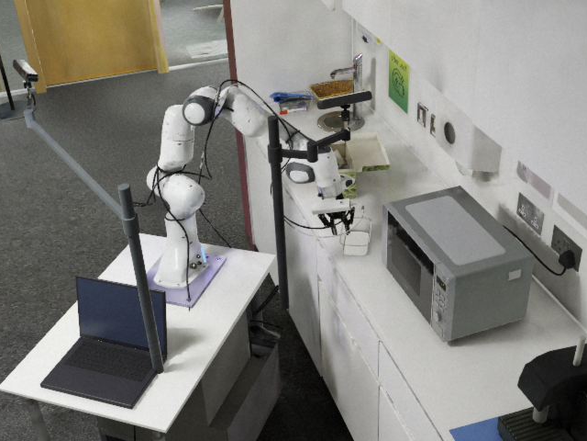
(1) Say how far the spot at pixel (366, 1) is from the laptop near (116, 359). (Unit: meters)
Solution: approx. 1.5 m
(2) Of the laptop near (116, 359) and the coffee machine near (559, 376), is the latter farther from the camera? Yes or no?
Solution: no
(3) Work out how far the grey microwave near (436, 233) is from the camera's viewpoint. (Unit: meters)
Solution: approx. 2.4 m
(4) Which one is deeper in the image, the spot at pixel (270, 79) or the spot at pixel (463, 352)?
Solution: the spot at pixel (270, 79)
(5) What's the camera's distance to the spot at pixel (577, 321) in meters?
Solution: approx. 2.4 m
(6) Does the spot at pixel (430, 405) sit beyond the 3 m mark from the camera? Yes or no?
Solution: no
